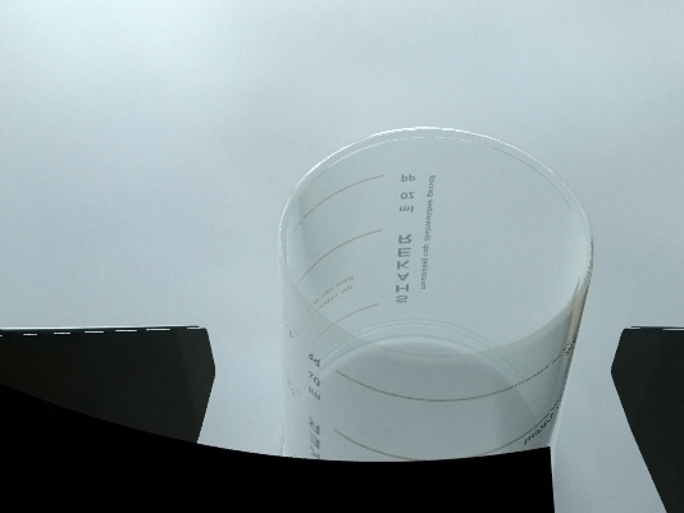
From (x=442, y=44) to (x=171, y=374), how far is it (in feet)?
1.100

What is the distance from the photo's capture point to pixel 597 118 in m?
0.346

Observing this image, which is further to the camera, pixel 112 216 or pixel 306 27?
pixel 306 27

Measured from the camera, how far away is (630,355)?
0.378ft

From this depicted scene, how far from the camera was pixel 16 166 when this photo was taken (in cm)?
34.0

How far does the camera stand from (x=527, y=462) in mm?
17

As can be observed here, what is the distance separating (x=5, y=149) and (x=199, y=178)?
0.102 metres

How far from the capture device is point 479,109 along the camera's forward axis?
355 millimetres

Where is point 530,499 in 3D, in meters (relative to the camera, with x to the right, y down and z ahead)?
(0.005, 0.007, 0.018)

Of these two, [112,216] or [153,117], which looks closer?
[112,216]

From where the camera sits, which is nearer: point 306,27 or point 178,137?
point 178,137

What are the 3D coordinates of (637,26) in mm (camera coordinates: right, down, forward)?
(176, -137, 401)

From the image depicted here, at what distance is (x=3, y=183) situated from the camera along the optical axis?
33.2cm

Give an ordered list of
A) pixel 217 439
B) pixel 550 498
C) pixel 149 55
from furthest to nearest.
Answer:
pixel 149 55, pixel 217 439, pixel 550 498

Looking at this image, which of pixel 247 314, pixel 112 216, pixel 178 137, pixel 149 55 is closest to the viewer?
pixel 247 314

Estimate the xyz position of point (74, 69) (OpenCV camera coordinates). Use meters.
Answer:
(-0.148, -0.104, 0.392)

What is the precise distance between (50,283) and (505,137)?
0.722ft

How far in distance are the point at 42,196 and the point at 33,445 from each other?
33.6cm

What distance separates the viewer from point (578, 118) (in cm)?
34.7

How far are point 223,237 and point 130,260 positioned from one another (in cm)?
4.0

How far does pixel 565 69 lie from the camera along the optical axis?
375mm

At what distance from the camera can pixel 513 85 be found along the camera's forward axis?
0.368 m

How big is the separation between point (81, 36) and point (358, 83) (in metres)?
0.170
